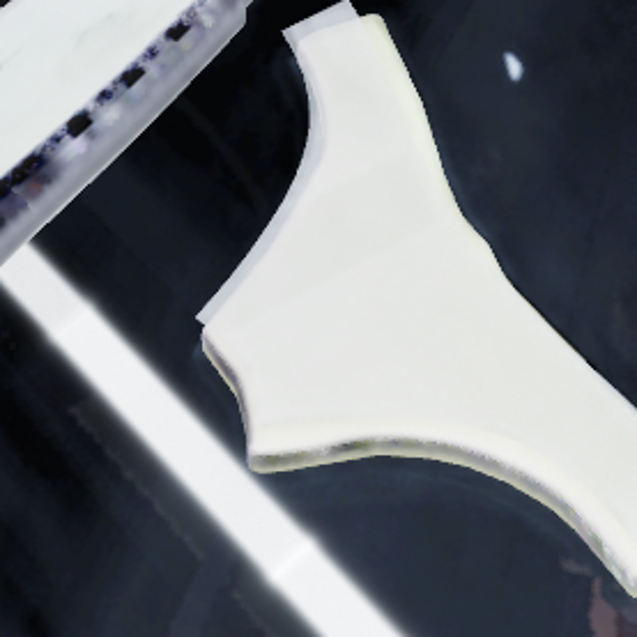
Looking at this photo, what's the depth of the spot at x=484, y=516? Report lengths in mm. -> Maybe 272 millimetres.
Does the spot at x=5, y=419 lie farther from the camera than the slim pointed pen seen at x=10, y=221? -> Yep
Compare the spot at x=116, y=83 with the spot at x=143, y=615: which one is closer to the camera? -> It's the spot at x=116, y=83.
